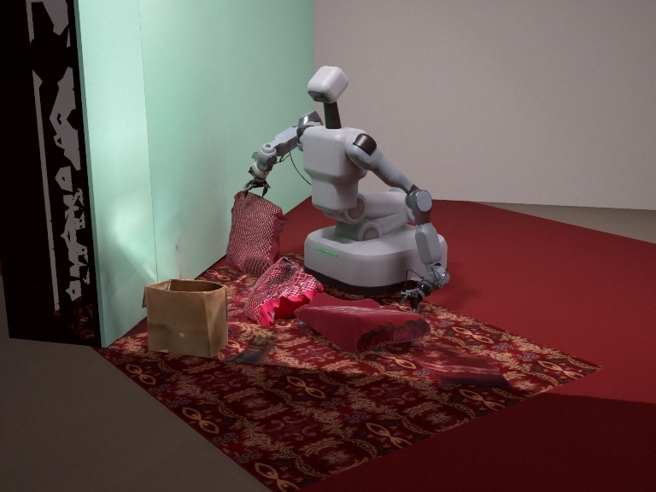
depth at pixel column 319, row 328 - 3.46 m
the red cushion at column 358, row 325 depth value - 3.27 m
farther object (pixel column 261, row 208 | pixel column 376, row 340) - pixel column 261, row 208
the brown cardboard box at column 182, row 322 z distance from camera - 3.32 m
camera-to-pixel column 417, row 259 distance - 3.98 m
